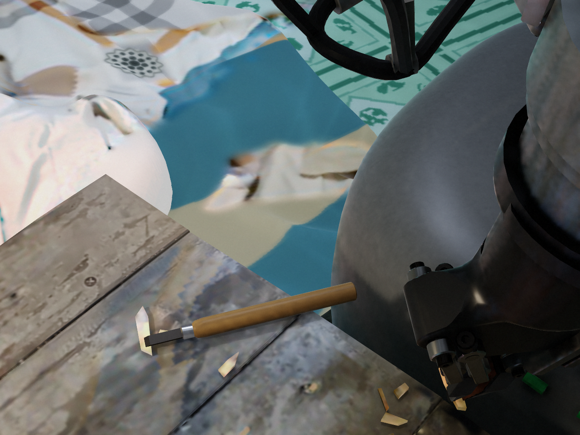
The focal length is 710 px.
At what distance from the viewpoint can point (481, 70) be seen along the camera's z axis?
26.24 inches

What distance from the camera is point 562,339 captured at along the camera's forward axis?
0.288m

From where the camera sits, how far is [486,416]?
0.489 meters

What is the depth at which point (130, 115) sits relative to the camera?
91.0 centimetres

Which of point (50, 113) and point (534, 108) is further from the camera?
point (50, 113)

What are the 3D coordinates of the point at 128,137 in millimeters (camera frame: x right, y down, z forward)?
(-201, -100, 886)

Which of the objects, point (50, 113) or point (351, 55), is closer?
point (351, 55)

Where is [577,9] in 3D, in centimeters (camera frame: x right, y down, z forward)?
(6.6, -4.8, 16.4)

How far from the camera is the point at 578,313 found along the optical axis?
23.3 cm

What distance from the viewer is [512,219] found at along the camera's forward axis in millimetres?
205

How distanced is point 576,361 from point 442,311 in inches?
2.93

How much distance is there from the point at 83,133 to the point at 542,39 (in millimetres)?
755

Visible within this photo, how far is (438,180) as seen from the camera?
56.0 cm

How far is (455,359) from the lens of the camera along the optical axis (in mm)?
282

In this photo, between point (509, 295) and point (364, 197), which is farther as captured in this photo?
point (364, 197)

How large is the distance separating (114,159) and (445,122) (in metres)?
0.407

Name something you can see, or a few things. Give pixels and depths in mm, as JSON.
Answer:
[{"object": "wood chip", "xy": [142, 315], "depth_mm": 452}, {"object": "wooden handled chisel", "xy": [296, 303], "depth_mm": 450}]

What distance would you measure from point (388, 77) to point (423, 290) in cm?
10.8
